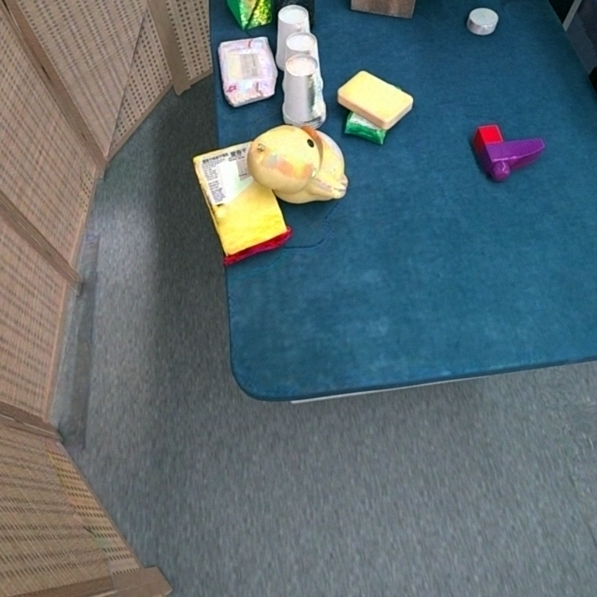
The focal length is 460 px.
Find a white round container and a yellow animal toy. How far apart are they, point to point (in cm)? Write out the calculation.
White round container: at (484, 25), depth ≈ 91.7 cm
Yellow animal toy: at (304, 170), depth ≈ 64.1 cm
Gap across the image ≈ 50.9 cm
Depth gap = 91.7 - 64.1 = 27.6 cm
Distance = sqrt(gap across the image^2 + depth gap^2) = sqrt(50.9^2 + 27.6^2) = 57.9 cm
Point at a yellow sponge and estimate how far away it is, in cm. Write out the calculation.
Position in the image: (390, 103)
Opposite edges: (346, 82), (402, 116)
Apparent span = sqrt((402 - 346)^2 + (116 - 82)^2) = 66 px
Actual span ≈ 11.6 cm
Depth = focal length * actual span / apparent span = 460 * 11.6 / 66 = 80.8 cm
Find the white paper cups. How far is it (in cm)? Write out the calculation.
Position in the image: (302, 72)
Opposite edges: (285, 88), (321, 88)
Apparent span = 321 - 285 = 36 px
Actual span ≈ 6.2 cm
Depth = focal length * actual span / apparent span = 460 * 6.2 / 36 = 79.2 cm
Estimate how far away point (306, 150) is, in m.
0.637
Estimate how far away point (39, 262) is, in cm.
133.0
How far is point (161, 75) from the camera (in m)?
1.817
